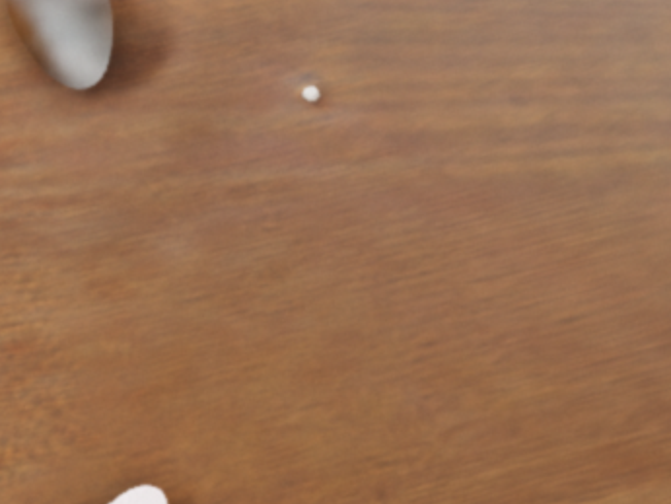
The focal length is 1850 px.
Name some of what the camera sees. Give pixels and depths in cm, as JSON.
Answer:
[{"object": "silver utensil", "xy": [67, 16], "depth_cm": 45.9}]

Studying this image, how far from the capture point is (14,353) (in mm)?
451

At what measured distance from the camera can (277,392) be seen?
45.9 cm

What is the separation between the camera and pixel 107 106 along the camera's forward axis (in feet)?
1.540

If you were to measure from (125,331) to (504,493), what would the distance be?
10.2 centimetres

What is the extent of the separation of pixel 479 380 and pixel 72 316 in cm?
10.3

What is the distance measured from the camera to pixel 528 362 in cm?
47.0

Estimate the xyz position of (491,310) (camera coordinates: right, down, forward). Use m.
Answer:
(0.039, 0.015, 0.472)

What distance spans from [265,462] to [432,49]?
0.384ft

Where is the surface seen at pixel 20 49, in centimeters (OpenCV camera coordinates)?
(-8.0, -5.2, 46.9)

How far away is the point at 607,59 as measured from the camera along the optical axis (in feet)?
1.617

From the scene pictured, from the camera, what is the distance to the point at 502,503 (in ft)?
1.512

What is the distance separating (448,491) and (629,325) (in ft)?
0.210

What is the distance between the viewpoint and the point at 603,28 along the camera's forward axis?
495 mm

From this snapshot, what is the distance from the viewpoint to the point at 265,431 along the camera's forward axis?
45.6cm
